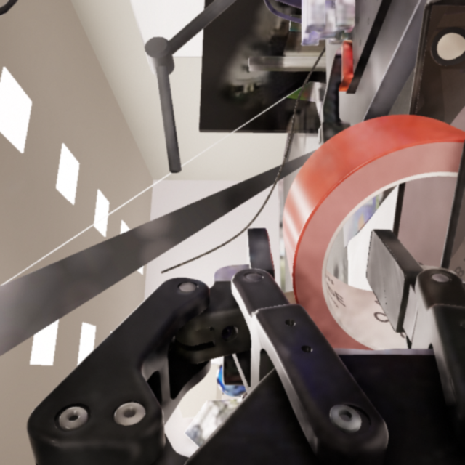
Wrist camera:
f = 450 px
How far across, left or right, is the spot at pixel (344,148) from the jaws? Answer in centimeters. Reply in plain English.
The TCP must translate sideways to align with the spot at pixel (344,148), by 1.1 cm right.
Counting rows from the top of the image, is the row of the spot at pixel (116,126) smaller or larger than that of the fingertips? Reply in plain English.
The row number is smaller for the spot at pixel (116,126).
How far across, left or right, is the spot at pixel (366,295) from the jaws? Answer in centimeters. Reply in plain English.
The TCP must translate sideways to align with the spot at pixel (366,295), by 3.3 cm right.
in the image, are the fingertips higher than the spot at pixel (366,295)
Yes.
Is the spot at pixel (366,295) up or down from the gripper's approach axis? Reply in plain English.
In gripper coordinates, pointing straight at the spot at pixel (366,295) requires the gripper to move down.
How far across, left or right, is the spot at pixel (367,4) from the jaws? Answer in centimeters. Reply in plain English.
The TCP must translate sideways to align with the spot at pixel (367,4), by 7.8 cm right.
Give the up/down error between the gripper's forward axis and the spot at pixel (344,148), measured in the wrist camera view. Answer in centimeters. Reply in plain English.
On the wrist cam picture, the spot at pixel (344,148) is away from where the fingers aim, vertically, by 3.6 cm up.
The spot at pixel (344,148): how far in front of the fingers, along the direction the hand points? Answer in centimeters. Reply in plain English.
Depth-wise, along the approach, the spot at pixel (344,148) lies in front of the fingers by 1.5 cm.
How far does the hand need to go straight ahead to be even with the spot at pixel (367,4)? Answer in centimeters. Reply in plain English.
Along the gripper's pointing direction, the spot at pixel (367,4) lies ahead of the fingertips by 26.5 cm.
